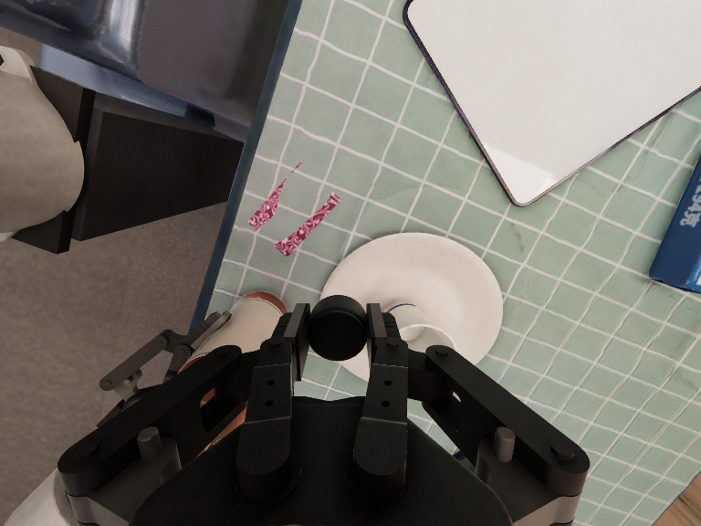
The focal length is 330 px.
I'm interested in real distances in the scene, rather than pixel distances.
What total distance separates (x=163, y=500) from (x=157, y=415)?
2.8 centimetres

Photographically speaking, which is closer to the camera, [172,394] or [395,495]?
[395,495]

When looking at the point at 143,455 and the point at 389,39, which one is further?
the point at 389,39

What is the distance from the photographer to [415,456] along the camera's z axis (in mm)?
83

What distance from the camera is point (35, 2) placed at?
0.28m

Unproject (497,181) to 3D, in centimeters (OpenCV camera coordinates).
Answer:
(15.0, -8.3, 33.4)

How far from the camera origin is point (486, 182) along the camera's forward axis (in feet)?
1.09

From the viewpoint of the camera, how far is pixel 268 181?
333 millimetres

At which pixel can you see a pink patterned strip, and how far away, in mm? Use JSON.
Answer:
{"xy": [319, 216], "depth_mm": 343}

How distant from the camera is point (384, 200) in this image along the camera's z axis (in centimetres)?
33.9

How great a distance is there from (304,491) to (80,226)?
1.321ft

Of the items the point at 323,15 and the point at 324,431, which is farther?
the point at 323,15

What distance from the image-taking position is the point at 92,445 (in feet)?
0.27

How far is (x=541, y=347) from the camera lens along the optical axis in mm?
388

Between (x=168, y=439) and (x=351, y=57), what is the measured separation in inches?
12.67

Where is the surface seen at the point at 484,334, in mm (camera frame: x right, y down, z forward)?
(153, 82, 373)

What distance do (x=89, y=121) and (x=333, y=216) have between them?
255 millimetres

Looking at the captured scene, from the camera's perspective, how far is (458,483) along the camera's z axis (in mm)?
76
